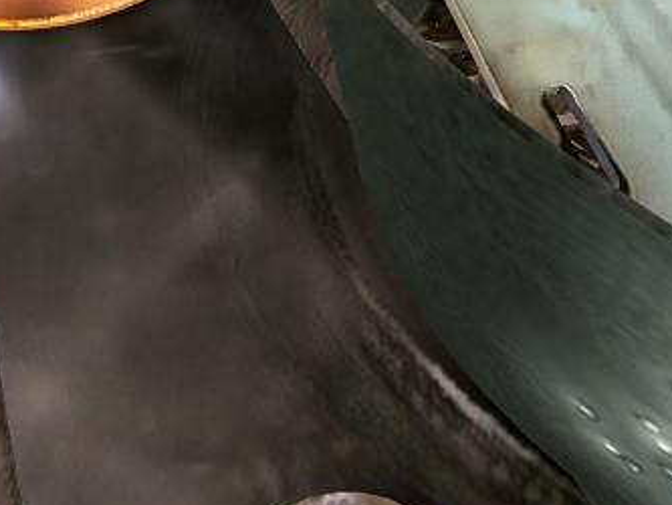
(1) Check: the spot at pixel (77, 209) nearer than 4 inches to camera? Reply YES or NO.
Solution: NO.
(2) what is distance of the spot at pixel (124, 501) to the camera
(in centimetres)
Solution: 12.1 centimetres.
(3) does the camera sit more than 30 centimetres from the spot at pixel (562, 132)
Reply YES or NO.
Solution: NO.
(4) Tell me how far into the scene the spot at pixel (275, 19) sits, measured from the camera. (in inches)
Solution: 8.2 inches.
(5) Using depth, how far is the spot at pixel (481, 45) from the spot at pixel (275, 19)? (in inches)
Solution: 3.7 inches.
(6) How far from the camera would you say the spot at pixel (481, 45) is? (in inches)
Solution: 5.4 inches.
